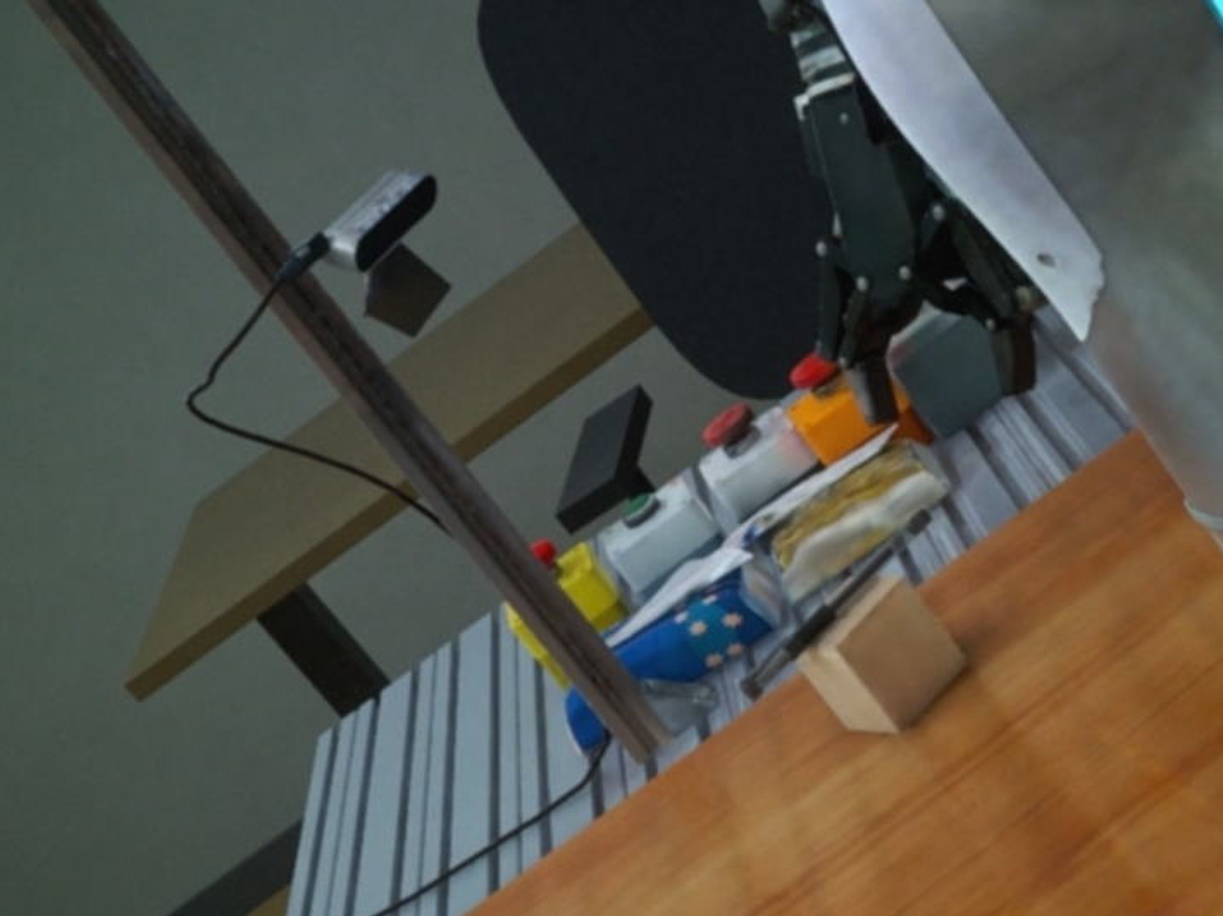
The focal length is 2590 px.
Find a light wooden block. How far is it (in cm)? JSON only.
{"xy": [884, 663], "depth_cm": 140.1}
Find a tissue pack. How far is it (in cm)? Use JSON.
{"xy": [805, 539], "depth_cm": 167.2}
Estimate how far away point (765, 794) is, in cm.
145.2
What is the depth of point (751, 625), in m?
1.655
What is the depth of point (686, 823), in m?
1.488
